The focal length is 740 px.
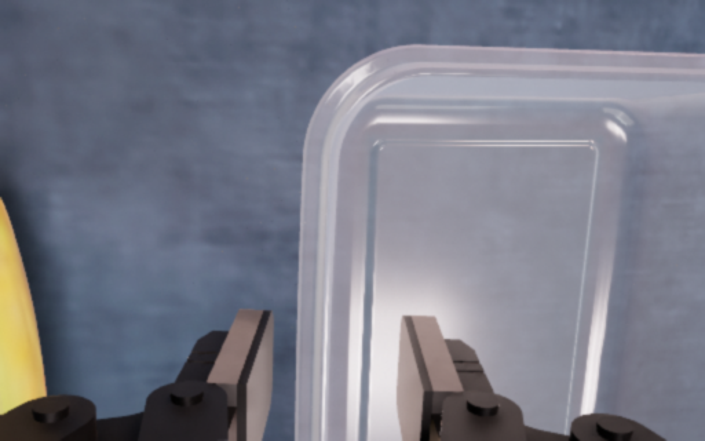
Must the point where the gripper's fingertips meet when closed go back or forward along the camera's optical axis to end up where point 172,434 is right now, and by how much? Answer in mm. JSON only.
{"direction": "back", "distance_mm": 50}

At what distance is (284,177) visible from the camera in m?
0.187

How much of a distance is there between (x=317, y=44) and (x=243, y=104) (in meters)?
0.023

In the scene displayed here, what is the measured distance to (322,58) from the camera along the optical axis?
182 mm

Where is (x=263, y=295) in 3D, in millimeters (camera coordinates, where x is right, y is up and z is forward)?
(-23, -20, 194)

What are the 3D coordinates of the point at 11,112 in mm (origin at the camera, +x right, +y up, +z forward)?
(-79, 25, 171)

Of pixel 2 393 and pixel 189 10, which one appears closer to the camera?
pixel 2 393

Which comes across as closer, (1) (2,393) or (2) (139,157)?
(1) (2,393)

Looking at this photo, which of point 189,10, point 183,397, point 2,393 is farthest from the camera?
point 189,10

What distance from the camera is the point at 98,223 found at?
0.595 ft

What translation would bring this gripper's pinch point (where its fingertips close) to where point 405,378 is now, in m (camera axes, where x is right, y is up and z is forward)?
(0.014, -0.001, -0.007)

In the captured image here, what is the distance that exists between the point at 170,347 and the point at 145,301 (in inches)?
0.57

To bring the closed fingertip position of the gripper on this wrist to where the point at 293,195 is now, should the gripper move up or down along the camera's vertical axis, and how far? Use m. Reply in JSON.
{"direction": "up", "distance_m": 0.037}

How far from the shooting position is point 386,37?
184 mm

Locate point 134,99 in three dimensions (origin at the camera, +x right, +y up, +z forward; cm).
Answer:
(-5.2, 2.9, 17.6)

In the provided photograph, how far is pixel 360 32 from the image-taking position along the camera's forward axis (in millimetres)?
182

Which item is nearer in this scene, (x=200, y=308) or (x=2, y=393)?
(x=2, y=393)

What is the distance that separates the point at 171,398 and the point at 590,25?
144 millimetres

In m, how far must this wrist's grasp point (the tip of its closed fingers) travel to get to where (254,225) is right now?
0.052

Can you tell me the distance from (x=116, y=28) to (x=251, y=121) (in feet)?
0.123

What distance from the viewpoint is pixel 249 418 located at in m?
0.125

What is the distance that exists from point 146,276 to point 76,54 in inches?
2.21

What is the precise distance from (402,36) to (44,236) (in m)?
0.100

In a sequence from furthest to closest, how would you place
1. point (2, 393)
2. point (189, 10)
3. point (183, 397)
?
point (189, 10), point (2, 393), point (183, 397)

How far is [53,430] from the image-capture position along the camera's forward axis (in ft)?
0.332

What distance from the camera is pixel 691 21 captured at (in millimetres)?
198

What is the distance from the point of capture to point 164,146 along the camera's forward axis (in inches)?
7.08
